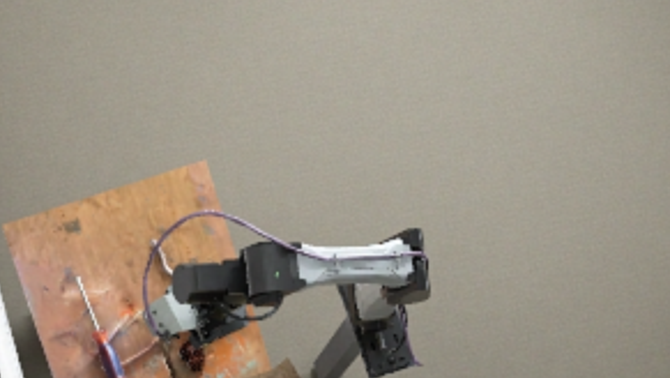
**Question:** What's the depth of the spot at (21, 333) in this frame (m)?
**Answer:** 4.3

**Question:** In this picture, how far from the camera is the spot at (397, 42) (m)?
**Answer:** 4.5

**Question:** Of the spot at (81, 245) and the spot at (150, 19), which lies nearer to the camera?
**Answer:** spot at (81, 245)

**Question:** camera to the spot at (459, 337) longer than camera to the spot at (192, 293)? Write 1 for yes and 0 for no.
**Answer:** 1

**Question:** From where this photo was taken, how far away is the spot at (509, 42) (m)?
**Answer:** 4.6

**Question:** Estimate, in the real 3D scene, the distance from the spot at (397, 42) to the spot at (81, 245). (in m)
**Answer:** 1.1

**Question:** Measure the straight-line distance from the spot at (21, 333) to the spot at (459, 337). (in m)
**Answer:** 0.9

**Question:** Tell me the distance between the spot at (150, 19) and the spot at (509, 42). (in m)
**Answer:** 0.7

